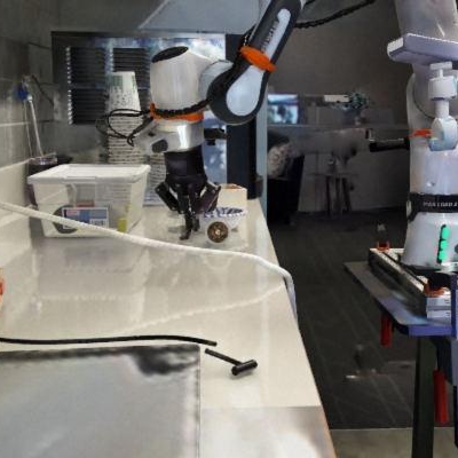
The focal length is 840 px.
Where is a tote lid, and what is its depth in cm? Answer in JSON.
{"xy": [53, 172], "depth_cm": 175.2}
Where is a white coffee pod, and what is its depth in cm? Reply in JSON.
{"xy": [223, 231], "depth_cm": 156.1}
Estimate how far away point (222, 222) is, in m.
1.562
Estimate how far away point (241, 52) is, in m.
1.464
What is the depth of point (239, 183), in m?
2.266
